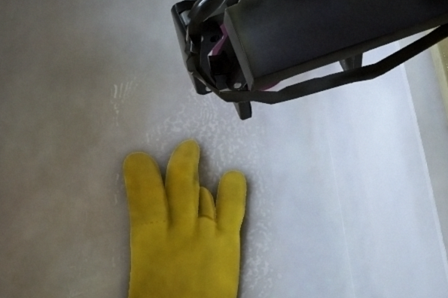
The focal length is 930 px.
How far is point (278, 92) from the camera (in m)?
0.47
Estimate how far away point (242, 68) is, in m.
0.43
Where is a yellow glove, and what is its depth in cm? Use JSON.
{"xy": [177, 220], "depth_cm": 77.7}
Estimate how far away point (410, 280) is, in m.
0.68
